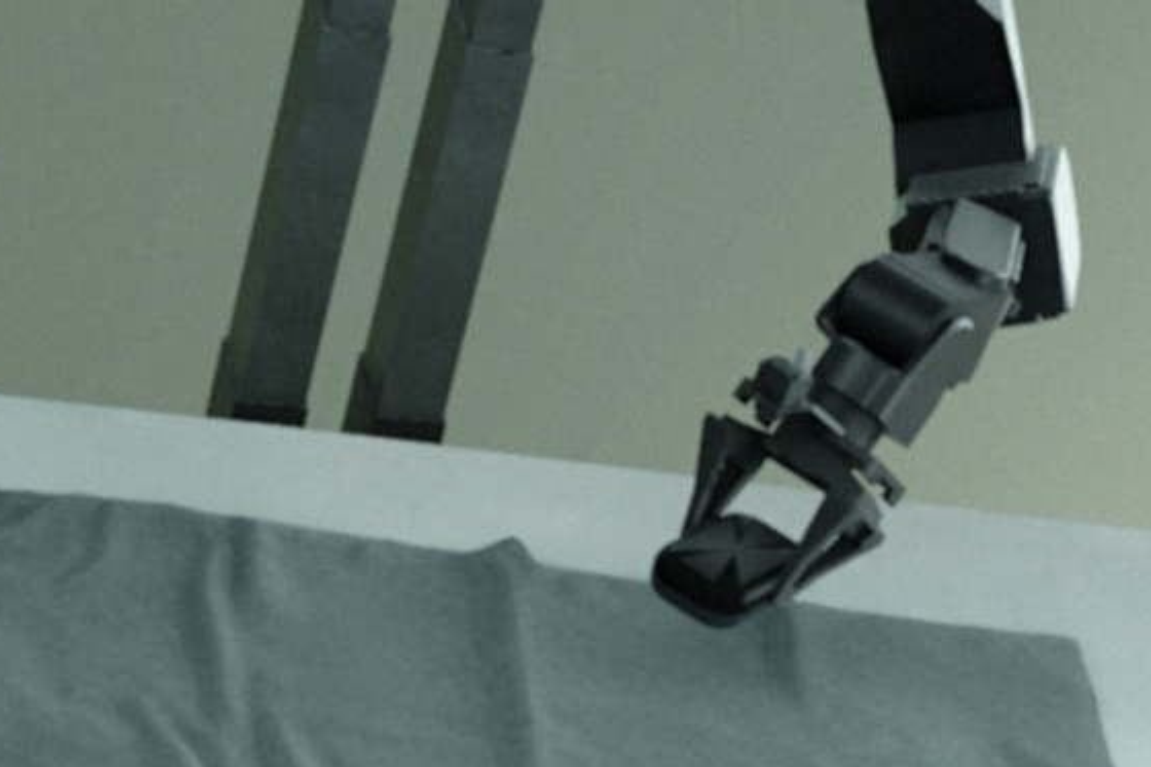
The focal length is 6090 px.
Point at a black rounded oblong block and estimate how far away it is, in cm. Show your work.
Pixel: (736, 582)
Opposite edges: (670, 541), (771, 592)
Apparent size = √((771 − 670)² + (592 − 541)²) = 113 px
Real size ≈ 6.6 cm
Depth = focal length × real size / apparent size = 6090 × 6.6 / 113 = 355.7 cm
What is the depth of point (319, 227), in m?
3.951
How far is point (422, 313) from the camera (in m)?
4.003
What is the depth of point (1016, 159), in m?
3.804
